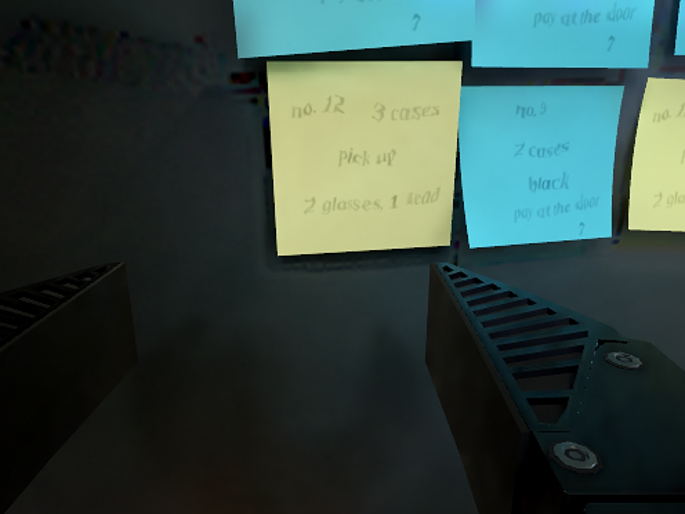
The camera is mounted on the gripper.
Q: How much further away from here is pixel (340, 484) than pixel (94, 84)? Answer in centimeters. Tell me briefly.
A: Depth difference is 10.0 centimetres.
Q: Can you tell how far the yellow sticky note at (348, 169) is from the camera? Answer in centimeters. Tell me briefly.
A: Its depth is about 19.8 centimetres.
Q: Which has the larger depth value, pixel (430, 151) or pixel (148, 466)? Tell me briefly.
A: I think pixel (148, 466).
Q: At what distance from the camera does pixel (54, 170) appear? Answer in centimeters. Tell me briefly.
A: About 18.3 centimetres from the camera.
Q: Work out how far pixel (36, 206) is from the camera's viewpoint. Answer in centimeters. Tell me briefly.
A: I'd say 18.7 centimetres.
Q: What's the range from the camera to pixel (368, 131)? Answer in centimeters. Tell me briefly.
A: Looks like 19.4 centimetres.
